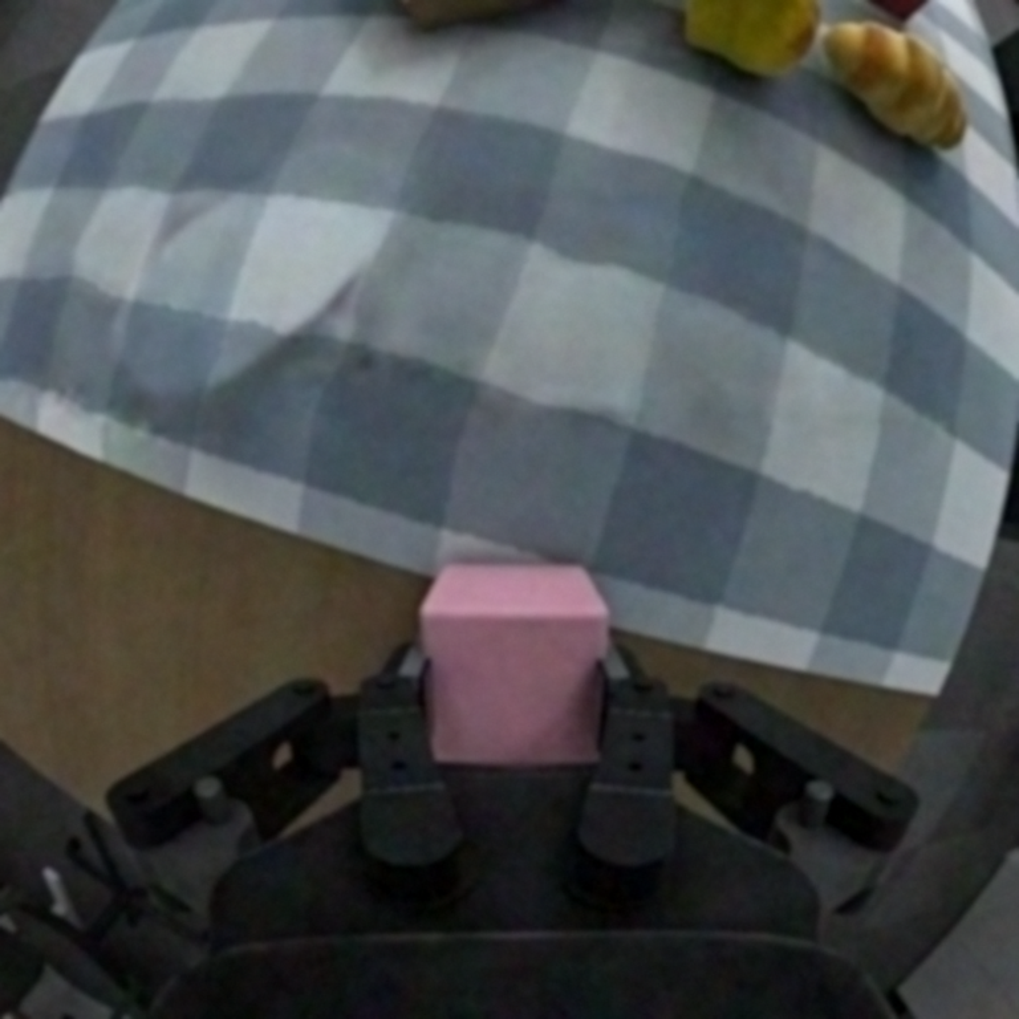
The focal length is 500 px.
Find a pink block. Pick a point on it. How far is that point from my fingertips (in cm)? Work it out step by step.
Where the fingertips would meet: pixel (512, 665), depth ≈ 14.7 cm
Pink block: pixel (506, 681), depth ≈ 12.7 cm
Ahead = object depth − fingertip depth = 12.7 − 14.7 = -2.0 cm
Right of the fingertips ≈ -0.2 cm
Down from the fingertips ≈ -0.2 cm
Total distance = √(ahead² + right² + down²) = √((-2.0)² + (-0.2)² + (-0.2)²) = 2.0 cm
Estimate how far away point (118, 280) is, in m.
0.159
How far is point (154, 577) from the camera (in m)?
0.175
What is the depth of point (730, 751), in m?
0.097
